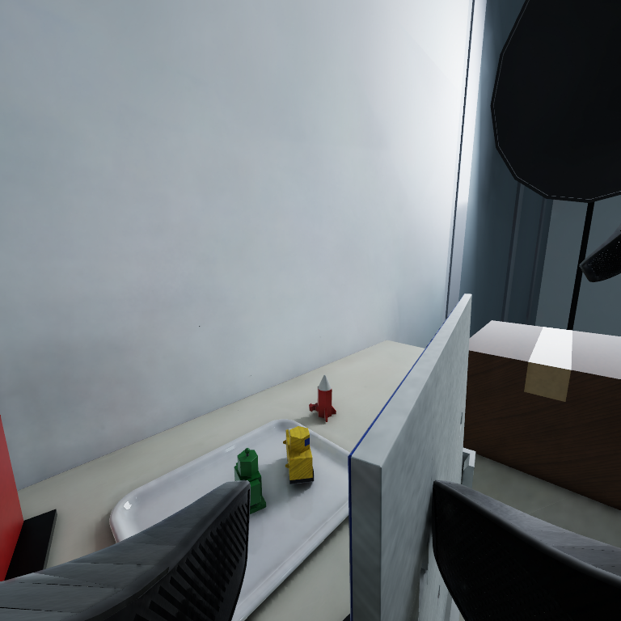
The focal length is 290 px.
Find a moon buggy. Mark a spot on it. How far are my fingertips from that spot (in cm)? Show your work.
Where the fingertips would meet: pixel (340, 516), depth ≈ 8.7 cm
Moon buggy: pixel (302, 469), depth ≈ 35.4 cm
Ahead = object depth - fingertip depth = 35.4 - 8.7 = 26.7 cm
Right of the fingertips ≈ -1.9 cm
Down from the fingertips ≈ 13.0 cm
Straight-line distance = √(ahead² + right² + down²) = √(26.7² + (-1.9)² + 13.0²) = 29.8 cm
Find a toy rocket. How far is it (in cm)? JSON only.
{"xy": [322, 408], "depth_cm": 51.2}
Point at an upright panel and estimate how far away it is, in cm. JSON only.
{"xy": [424, 449], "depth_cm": 6.9}
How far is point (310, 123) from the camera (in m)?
0.619
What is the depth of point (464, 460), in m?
0.231
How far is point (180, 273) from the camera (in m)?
0.466
